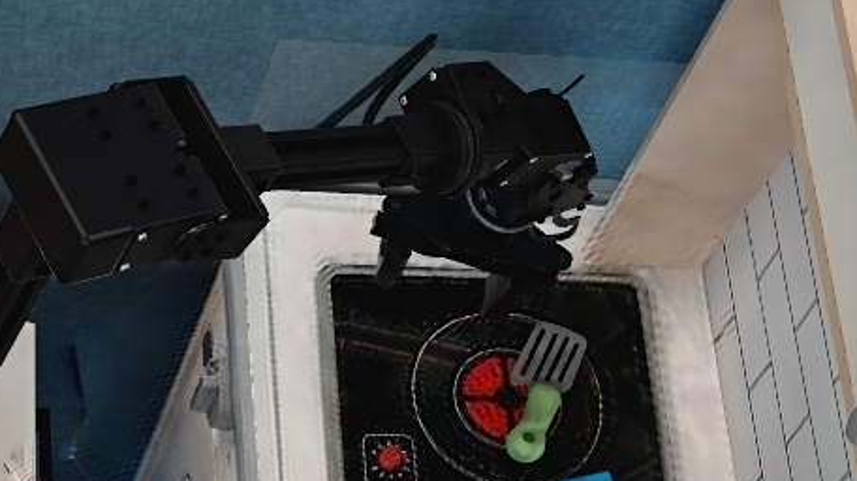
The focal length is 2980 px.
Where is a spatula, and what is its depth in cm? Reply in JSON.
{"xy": [540, 403], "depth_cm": 161.9}
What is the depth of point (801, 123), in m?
1.401
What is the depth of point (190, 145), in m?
1.281
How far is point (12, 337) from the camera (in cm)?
129.6
